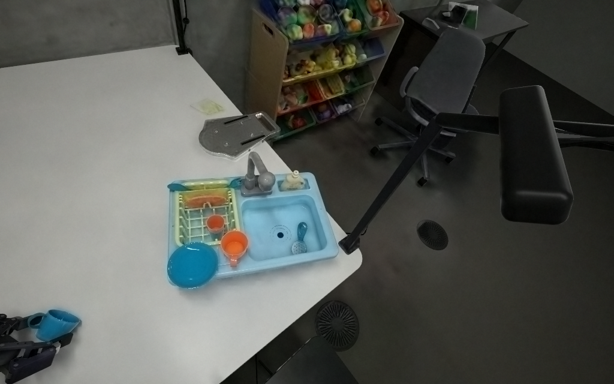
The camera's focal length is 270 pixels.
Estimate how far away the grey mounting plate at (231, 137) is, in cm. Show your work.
Real span ≈ 28.0 cm
Opposite edges: (199, 144), (279, 131)
Apparent span = √((279 - 199)² + (144 - 131)²) = 81 px
Distance = focal length × real span / apparent span = 270 × 28.0 / 81 = 93.3 cm
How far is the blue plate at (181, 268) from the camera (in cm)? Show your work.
Real span ≈ 9.9 cm
Opposite edges: (176, 249), (208, 281)
Apparent span = √((208 - 176)² + (281 - 249)²) = 45 px
Distance = focal length × real span / apparent span = 270 × 9.9 / 45 = 59.4 cm
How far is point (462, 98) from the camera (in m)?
1.589
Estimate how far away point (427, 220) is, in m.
1.779
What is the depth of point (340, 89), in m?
1.753
